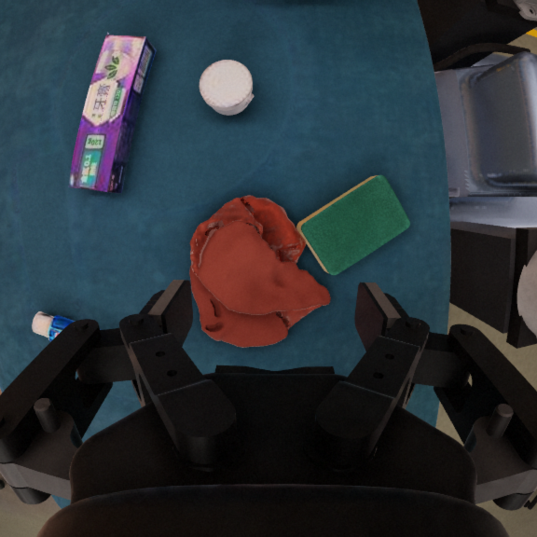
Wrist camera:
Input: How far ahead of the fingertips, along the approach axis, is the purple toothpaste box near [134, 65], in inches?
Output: 9.0 inches
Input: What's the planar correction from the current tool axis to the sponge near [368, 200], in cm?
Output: Right 10.2 centimetres / up 1.5 centimetres
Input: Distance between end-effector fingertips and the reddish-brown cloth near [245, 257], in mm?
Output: 200 millimetres
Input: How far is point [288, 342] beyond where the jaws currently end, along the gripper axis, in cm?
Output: 22.3 centimetres
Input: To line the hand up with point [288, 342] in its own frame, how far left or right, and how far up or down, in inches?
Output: Right 0.7 inches / down 6.2 inches
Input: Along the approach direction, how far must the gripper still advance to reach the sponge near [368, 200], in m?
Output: 0.222 metres
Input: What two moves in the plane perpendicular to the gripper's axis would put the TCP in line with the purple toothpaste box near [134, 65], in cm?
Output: Left 15.4 centimetres / up 17.2 centimetres
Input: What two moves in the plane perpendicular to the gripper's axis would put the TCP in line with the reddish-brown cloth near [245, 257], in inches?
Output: Left 1.1 inches / down 1.6 inches
